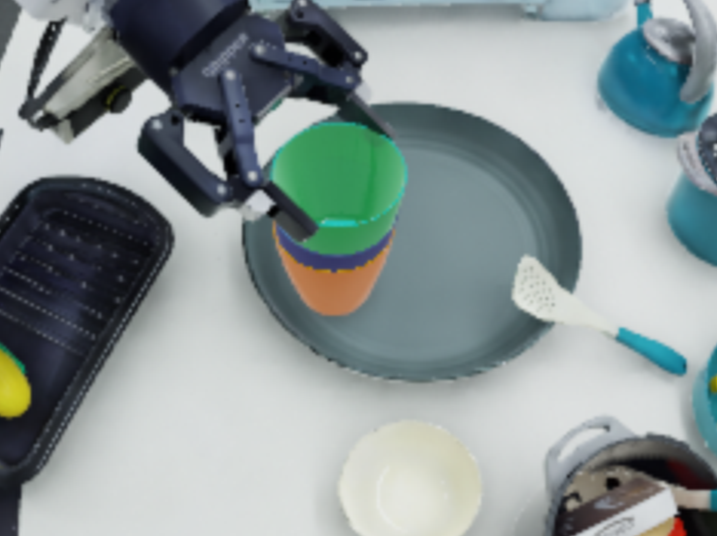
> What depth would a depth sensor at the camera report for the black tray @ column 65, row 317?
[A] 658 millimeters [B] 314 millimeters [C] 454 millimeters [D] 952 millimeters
C
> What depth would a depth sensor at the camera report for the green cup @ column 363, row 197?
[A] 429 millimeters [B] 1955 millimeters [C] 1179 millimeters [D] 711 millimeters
A
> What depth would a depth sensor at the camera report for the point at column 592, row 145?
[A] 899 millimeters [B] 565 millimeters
B
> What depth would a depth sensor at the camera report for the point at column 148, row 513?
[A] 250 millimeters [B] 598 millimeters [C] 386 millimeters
C
